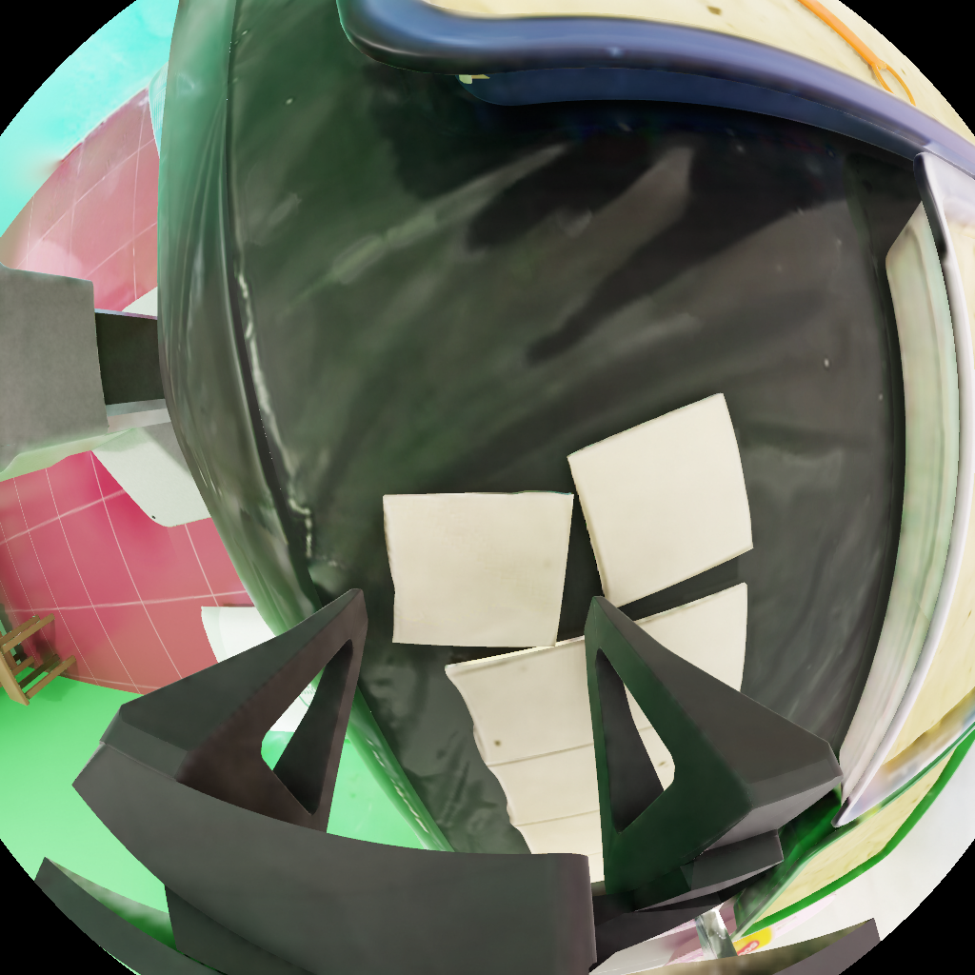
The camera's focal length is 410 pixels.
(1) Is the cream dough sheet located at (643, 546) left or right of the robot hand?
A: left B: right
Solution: B
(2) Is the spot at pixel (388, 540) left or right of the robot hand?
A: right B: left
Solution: B
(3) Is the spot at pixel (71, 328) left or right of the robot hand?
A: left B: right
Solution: A
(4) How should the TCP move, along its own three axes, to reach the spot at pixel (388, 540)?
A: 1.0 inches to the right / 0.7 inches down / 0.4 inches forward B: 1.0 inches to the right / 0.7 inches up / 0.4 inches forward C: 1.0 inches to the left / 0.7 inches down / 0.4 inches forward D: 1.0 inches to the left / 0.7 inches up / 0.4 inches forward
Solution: D
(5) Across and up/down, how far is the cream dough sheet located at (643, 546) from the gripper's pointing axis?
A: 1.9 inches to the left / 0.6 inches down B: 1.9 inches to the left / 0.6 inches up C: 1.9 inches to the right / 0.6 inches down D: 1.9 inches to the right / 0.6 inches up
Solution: D
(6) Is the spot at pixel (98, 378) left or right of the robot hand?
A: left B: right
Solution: A
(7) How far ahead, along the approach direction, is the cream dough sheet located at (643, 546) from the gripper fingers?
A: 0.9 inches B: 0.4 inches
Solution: B
